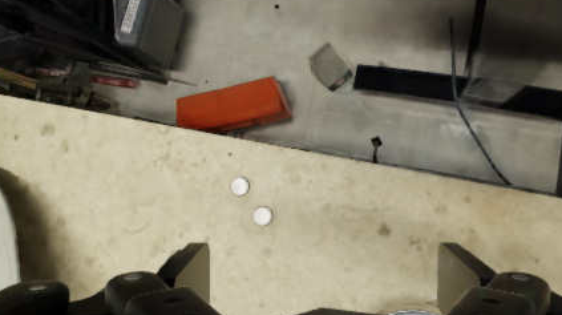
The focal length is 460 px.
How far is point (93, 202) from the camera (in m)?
0.384
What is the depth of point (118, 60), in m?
1.371
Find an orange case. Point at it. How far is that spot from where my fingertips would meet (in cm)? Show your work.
Where the fingertips would meet: pixel (322, 265), depth ≈ 15.9 cm
Orange case: pixel (257, 97), depth ≈ 126.2 cm
Forward = object depth − fingertip depth = 126.2 − 15.9 = 110.3 cm
Right of the fingertips ≈ -15.5 cm
Down from the fingertips ≈ -13.3 cm
Straight-line distance = √(forward² + right² + down²) = √(110.3² + (-15.5)² + (-13.3)²) = 112.2 cm
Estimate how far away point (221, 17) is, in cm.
140.4
